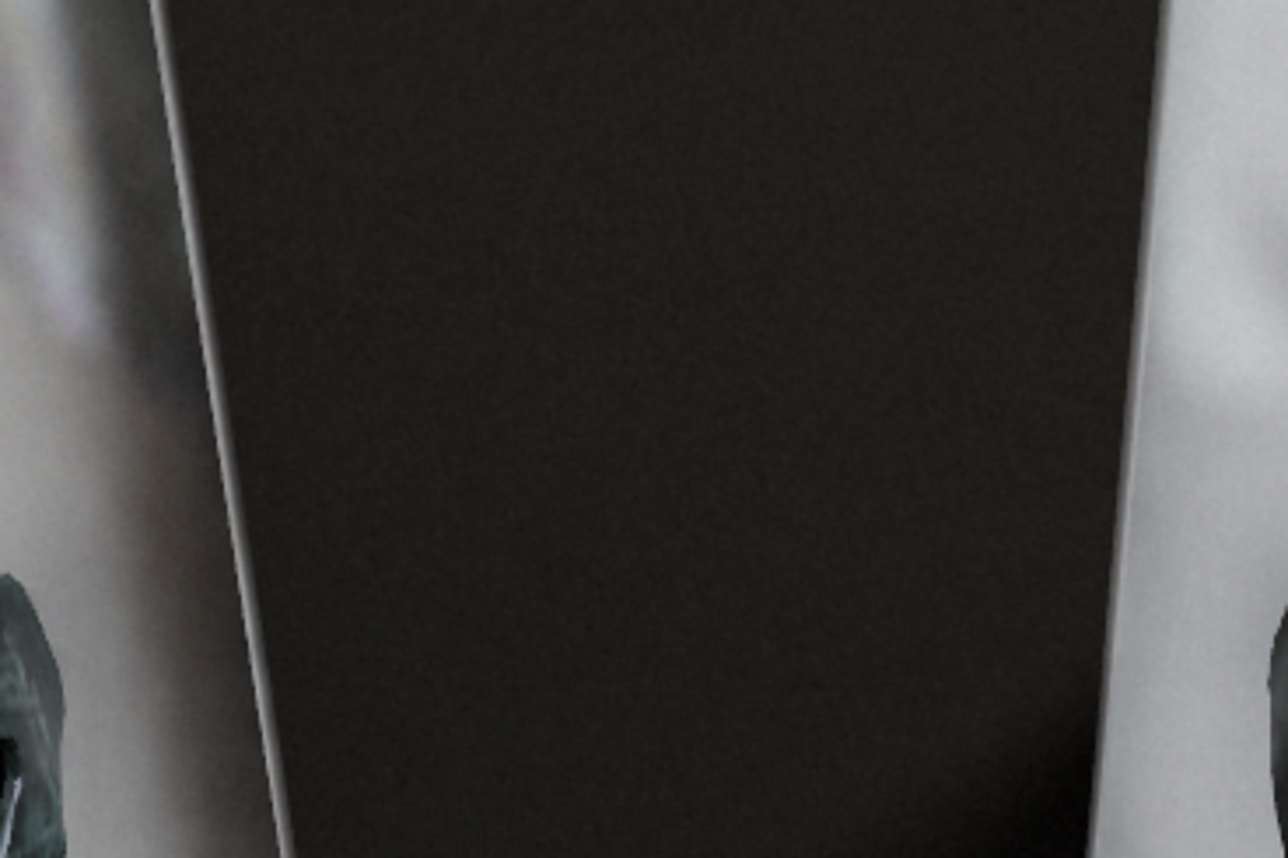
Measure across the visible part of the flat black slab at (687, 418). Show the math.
Physical size ≈ 7.1 cm
Opposite edges: (213, 418), (1141, 418)
Size in the image = 1141 − 213 = 928 px
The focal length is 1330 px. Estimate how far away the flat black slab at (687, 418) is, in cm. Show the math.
Distance = focal length × physical size / size in the image = 1330 × 7.1 / 928 = 10.2 cm
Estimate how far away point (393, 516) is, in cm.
10.4
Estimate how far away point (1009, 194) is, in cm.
9.8
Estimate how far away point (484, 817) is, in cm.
11.2
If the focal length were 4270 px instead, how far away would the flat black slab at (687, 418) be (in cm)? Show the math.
Distance = focal length × physical size / size in the image = 4270 × 7.1 / 928 = 32.7 cm
